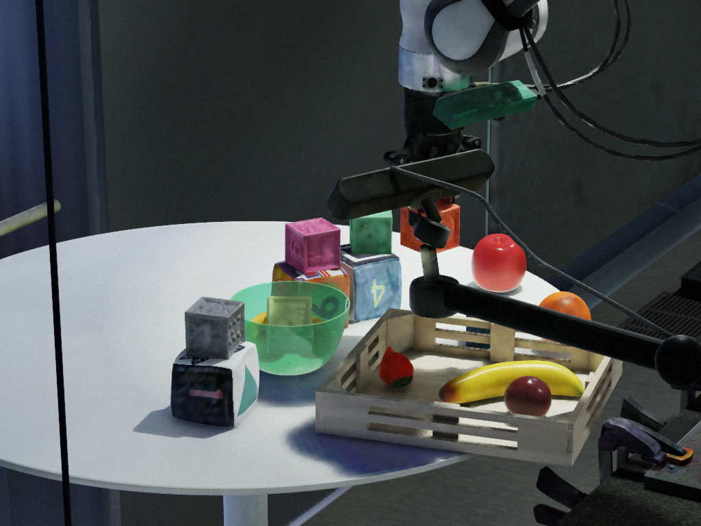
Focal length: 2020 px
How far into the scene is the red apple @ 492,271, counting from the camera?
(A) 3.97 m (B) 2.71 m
B

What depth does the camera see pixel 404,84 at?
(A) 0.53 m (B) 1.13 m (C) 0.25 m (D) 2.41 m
D

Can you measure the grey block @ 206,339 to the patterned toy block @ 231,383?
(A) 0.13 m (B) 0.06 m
B

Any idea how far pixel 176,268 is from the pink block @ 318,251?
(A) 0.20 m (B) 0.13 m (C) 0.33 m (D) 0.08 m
C

